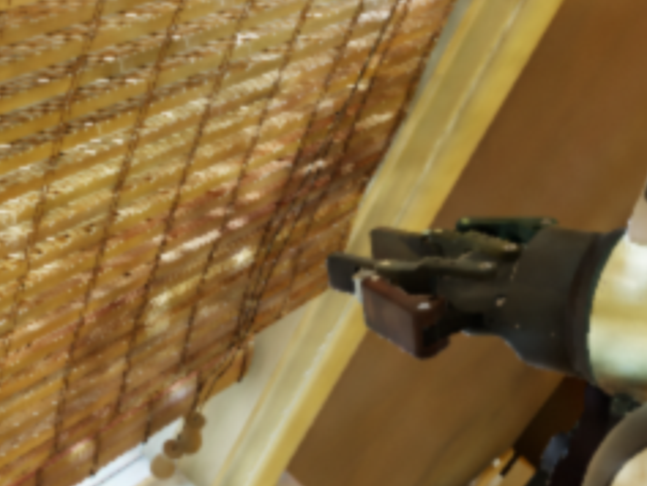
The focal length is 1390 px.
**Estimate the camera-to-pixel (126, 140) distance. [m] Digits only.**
0.646

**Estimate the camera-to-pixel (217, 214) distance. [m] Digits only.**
0.767

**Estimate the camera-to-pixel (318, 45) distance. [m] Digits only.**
0.724

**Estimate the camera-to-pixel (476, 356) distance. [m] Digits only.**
1.593

